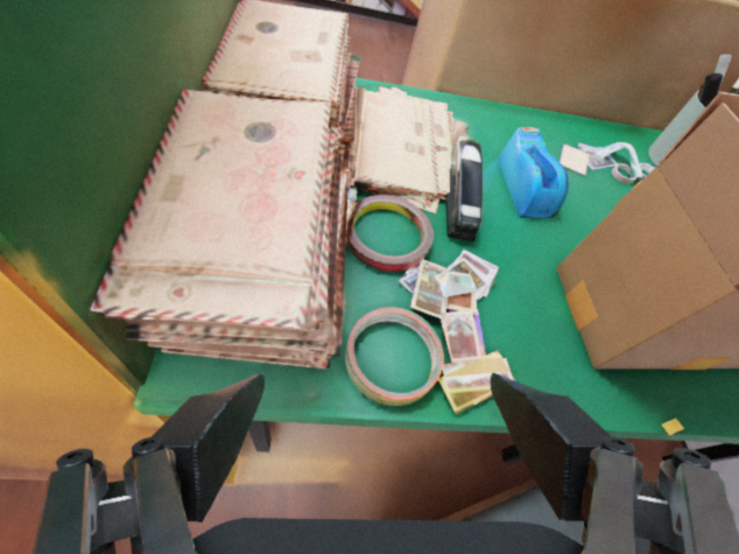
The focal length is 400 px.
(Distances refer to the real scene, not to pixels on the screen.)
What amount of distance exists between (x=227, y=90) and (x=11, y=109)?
0.260 metres

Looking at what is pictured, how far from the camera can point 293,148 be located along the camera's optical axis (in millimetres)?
313

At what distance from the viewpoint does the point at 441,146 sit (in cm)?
52.6

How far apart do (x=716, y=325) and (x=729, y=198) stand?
107mm

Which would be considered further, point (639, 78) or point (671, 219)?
point (639, 78)

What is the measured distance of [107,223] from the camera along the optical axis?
23.9 cm

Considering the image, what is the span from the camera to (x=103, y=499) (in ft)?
0.275

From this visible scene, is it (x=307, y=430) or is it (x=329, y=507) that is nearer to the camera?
(x=329, y=507)

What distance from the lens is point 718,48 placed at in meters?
0.568

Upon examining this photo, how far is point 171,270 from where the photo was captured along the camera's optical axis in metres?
0.245

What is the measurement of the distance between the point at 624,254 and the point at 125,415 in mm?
488

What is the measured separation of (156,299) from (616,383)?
1.343 feet

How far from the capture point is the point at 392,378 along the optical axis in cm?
35.5

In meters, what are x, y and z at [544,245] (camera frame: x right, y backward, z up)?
(0.210, -0.477, 0.038)

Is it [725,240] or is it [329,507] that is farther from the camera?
[329,507]

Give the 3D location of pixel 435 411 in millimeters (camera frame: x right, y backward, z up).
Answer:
(57, -346, -116)

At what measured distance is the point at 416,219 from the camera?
0.451m

